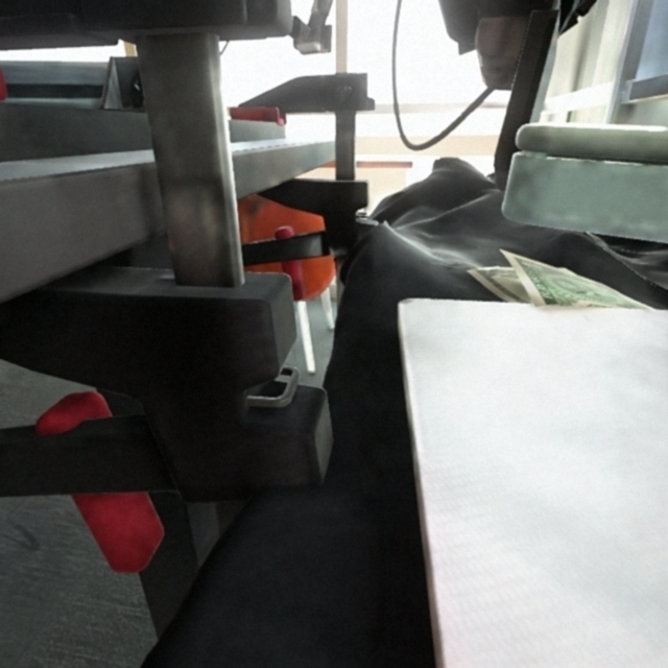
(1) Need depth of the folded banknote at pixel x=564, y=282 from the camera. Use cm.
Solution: It's 21 cm away.
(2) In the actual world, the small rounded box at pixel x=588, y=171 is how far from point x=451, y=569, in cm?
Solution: 8 cm or so.
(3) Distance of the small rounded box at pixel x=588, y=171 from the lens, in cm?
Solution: Its depth is about 9 cm.
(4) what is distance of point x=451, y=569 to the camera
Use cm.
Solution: I'd say 7 cm.
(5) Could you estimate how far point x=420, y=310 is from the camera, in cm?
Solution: The depth is 17 cm.
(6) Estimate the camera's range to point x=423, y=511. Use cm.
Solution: Close to 8 cm.
